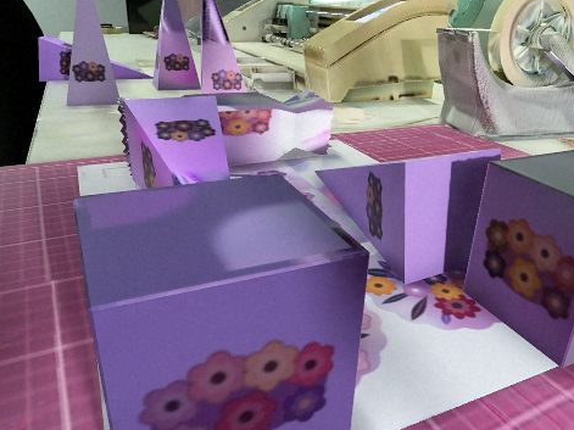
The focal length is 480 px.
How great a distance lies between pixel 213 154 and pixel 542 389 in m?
0.20

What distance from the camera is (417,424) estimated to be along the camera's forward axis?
0.480 ft

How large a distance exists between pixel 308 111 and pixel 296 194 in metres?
0.25

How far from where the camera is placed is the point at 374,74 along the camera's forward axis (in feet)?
2.00

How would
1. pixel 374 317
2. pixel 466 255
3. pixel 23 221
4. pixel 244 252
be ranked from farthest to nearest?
pixel 23 221 → pixel 466 255 → pixel 374 317 → pixel 244 252

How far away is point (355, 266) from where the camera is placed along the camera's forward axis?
0.11 metres

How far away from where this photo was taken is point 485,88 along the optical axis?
465 millimetres

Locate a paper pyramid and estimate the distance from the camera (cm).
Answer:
[88, 77], 57.0 cm

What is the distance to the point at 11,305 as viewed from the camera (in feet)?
0.68

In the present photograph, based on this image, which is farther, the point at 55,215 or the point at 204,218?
the point at 55,215

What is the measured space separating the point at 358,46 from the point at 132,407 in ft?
1.84

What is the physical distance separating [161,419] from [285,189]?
0.07 metres

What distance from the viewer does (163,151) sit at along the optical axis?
271 mm

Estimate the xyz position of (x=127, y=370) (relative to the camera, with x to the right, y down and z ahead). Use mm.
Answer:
(-31, 30, 96)

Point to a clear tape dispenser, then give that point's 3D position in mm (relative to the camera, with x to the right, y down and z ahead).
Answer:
[469, 90], at (184, -125, 476)

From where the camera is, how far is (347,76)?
59.8 cm

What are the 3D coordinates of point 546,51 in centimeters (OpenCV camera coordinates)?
(26.5, -16.7, 48.0)

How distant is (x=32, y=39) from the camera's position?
88.4cm
